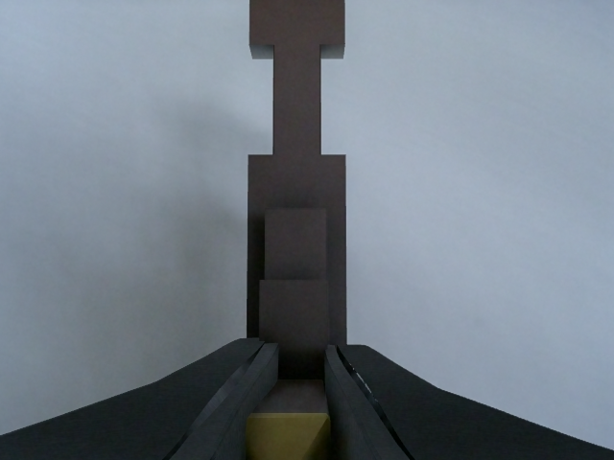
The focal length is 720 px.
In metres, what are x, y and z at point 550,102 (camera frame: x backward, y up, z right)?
(-0.201, 0.036, 0.068)

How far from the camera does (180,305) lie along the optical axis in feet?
0.65

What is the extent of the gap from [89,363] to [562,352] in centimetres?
12.9

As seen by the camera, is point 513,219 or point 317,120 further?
point 513,219

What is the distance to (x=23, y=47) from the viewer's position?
0.20 m

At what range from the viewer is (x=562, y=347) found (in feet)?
0.65

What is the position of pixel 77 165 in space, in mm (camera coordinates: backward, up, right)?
(-198, 18, -63)

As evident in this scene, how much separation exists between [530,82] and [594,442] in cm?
10.1

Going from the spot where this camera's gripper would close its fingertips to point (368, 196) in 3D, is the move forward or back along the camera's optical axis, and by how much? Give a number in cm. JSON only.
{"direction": "forward", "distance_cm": 10.1}

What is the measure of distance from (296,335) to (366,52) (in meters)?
0.13

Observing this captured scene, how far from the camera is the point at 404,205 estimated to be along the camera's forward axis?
0.652 ft

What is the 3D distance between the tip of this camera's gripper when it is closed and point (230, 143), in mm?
110

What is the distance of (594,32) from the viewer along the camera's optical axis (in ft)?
0.66

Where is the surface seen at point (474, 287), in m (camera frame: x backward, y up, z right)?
(-0.198, -0.016, 0.046)

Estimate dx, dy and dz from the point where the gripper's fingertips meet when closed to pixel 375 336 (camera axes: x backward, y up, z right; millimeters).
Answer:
(-99, -16, 21)

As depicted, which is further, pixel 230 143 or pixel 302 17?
pixel 230 143

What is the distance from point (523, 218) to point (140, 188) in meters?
0.11

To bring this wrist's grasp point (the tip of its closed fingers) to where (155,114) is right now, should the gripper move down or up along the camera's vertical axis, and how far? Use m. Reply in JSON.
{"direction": "up", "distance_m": 0.046}

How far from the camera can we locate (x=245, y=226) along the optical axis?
0.20 metres

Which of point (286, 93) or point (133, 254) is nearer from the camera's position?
point (286, 93)

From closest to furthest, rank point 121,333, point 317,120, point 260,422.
1. point 260,422
2. point 317,120
3. point 121,333

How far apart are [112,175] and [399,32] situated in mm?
89

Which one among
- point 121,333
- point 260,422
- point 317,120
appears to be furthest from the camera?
point 121,333

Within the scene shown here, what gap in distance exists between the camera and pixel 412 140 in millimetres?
200

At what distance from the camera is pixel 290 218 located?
0.11 m

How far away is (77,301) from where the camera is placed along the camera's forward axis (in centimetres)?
19.6
